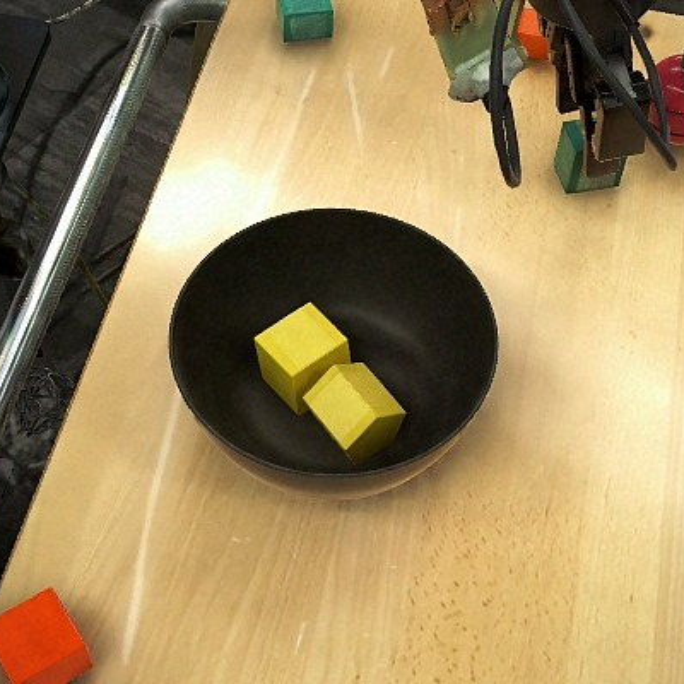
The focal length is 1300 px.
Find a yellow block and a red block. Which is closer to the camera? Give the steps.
Yellow block: at (347, 395), depth ≈ 67.9 cm
Red block: at (36, 648), depth ≈ 59.8 cm
Compare the depths: 59.8 < 67.9
Closer to the camera: red block
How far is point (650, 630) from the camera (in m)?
0.661
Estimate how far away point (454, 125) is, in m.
0.853
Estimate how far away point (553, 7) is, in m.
0.678
